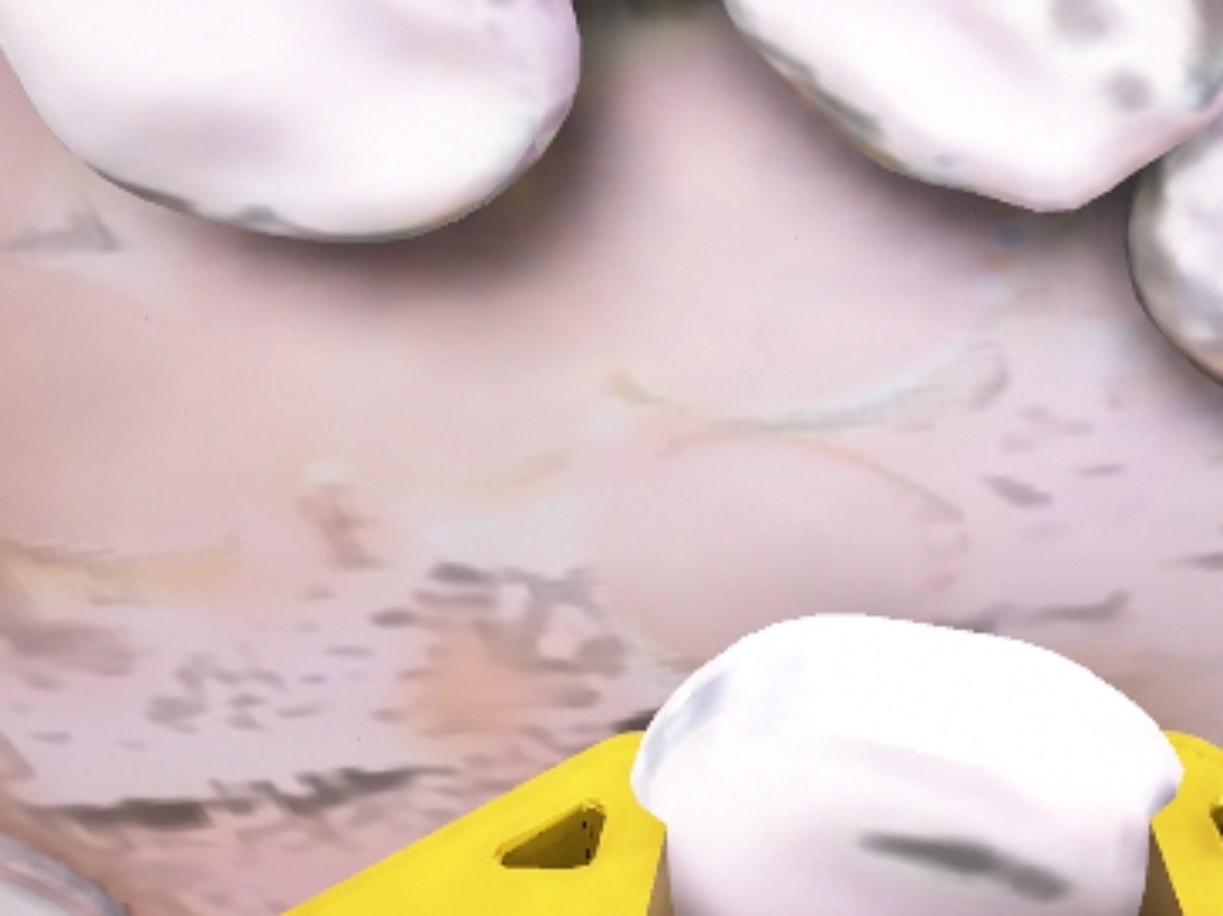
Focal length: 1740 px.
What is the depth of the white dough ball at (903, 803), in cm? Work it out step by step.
True size ≈ 3.0 cm
Opposite edges: (640, 803), (1168, 803)
Size in the image = 1168 - 640 = 528 px
Depth = focal length * true size / size in the image = 1740 * 3.0 / 528 = 9.9 cm
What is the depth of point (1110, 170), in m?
0.11
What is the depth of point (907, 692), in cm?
9.3
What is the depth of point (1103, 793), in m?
0.10
